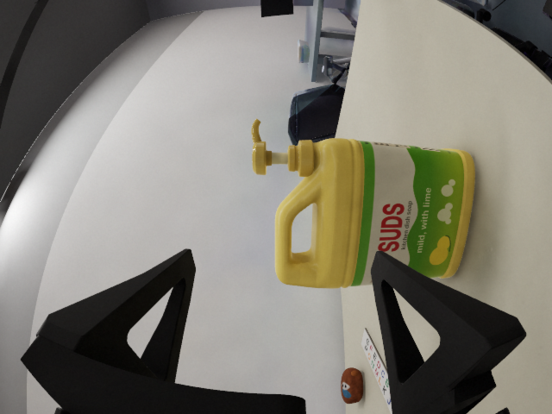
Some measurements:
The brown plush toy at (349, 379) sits 47.6 cm from the camera.
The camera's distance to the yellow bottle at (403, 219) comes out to 21.3 cm.
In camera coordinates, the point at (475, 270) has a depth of 20.0 cm.
